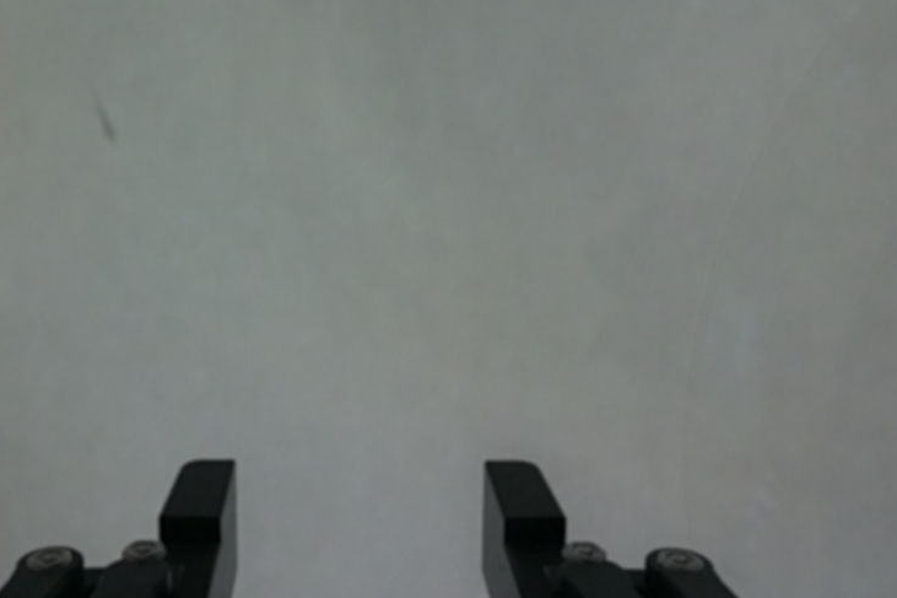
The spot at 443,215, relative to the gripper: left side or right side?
right
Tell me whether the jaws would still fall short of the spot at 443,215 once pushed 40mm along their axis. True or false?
true
